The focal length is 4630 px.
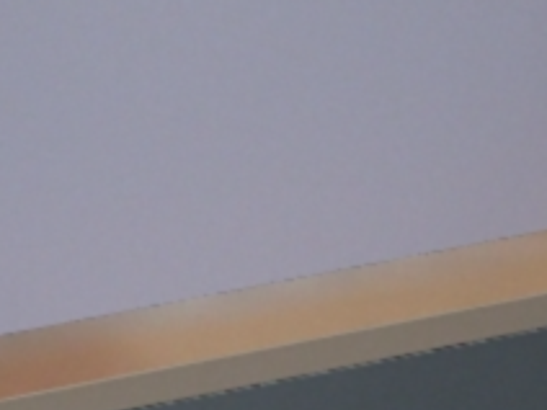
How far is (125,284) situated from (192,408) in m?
0.040

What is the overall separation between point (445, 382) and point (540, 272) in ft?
0.137

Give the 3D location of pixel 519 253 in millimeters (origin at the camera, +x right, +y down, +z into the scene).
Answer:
(70, 14, 1323)

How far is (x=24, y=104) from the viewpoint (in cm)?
125.0

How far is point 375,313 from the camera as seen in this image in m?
1.297

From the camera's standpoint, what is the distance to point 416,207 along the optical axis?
1313mm

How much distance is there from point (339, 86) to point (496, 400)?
10.7 centimetres

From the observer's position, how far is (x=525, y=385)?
4.333ft

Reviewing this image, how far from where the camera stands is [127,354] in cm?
128.0

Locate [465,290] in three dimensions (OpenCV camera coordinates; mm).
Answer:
(54, 24, 1307)

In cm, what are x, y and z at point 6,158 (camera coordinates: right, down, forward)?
(-7.3, -1.3, 125.7)

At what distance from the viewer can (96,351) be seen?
1.281 metres

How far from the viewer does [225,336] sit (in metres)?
1.287

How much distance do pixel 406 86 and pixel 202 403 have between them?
0.344ft

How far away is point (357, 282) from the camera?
4.299ft

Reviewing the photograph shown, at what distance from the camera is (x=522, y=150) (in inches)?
51.77
